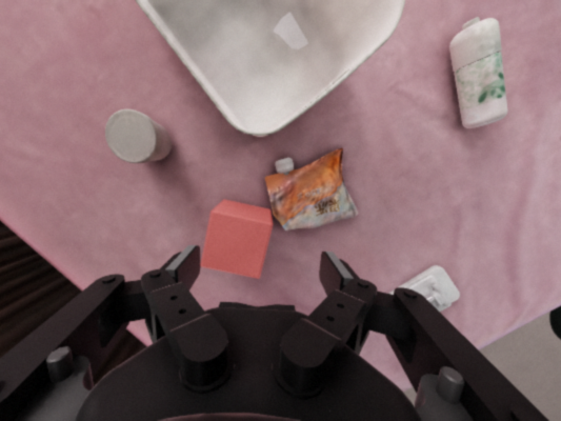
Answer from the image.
- direct distance the red block at (x=236, y=241)–the orange pouch at (x=301, y=188) (centimeters): 10
- distance from camera to the orange pouch at (x=301, y=188) (centimeters): 26
- real distance the white round jar at (x=165, y=152) to the point at (x=185, y=15) (centimeters): 16
- range the point at (x=422, y=154) to the point at (x=405, y=140) (centimeters): 3
